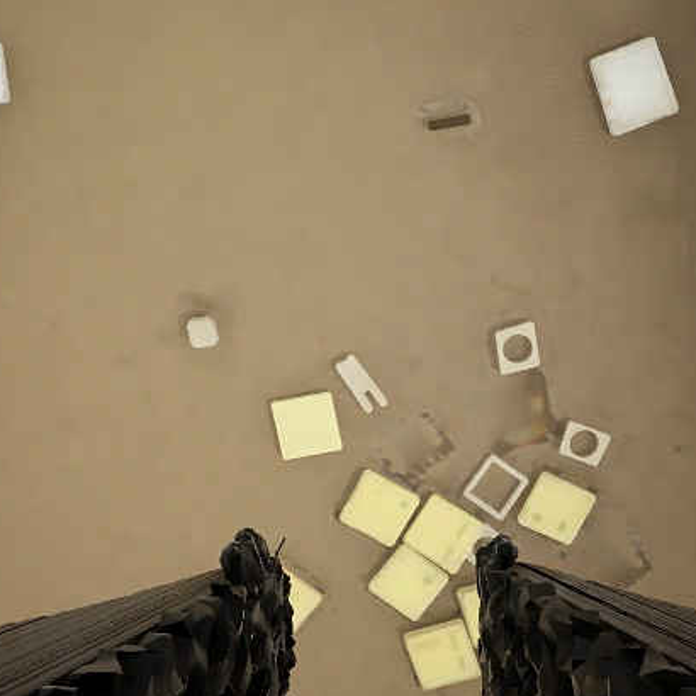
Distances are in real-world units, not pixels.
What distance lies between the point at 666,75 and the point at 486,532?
0.110 meters

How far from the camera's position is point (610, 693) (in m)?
0.040

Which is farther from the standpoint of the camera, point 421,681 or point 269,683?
point 421,681

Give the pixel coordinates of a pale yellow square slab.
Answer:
[301,418]

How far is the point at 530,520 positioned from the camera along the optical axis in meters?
0.198

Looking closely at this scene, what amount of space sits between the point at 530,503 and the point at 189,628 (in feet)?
0.519

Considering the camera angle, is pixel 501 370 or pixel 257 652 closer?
pixel 257 652

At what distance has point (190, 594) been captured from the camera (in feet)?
0.194

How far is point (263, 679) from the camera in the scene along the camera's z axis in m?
0.073

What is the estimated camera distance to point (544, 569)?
72mm

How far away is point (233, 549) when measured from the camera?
0.220 feet

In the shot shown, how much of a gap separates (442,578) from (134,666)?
0.169m

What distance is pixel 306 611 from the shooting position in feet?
0.674

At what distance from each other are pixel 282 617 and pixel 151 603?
32 mm

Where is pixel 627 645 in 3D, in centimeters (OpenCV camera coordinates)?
(1.4, 1.4, 4.1)

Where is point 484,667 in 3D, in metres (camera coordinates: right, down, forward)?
(0.013, 0.030, 0.080)

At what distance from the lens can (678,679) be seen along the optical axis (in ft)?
0.113

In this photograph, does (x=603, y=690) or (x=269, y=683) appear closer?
(x=603, y=690)
